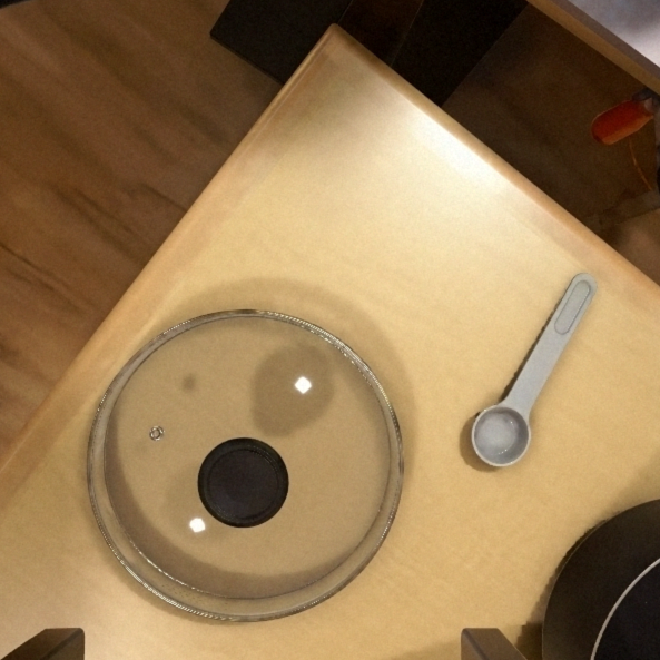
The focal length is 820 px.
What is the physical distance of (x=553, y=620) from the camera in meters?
0.552

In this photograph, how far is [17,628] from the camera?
21.78 inches

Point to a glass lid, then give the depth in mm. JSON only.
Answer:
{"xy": [239, 471], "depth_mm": 479}

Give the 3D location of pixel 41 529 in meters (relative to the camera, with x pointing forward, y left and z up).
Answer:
(0.553, 0.197, -0.136)

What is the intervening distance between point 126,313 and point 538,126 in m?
0.985

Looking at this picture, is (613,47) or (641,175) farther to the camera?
(641,175)

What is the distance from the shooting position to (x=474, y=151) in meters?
0.567

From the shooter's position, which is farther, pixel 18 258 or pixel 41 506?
pixel 18 258

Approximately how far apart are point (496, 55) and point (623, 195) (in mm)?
311

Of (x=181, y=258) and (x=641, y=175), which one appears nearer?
(x=181, y=258)

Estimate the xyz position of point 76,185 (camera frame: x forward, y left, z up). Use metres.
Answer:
(1.301, 0.404, 0.230)

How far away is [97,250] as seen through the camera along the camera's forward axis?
130.6 centimetres

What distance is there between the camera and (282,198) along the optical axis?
55.8 cm

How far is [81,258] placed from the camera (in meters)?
1.305

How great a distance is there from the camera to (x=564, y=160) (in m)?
1.357

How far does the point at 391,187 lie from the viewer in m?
0.563

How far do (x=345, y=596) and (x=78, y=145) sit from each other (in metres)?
0.965

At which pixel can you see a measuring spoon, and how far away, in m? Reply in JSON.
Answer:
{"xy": [489, 435], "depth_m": 0.569}

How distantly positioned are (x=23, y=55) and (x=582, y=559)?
1146mm
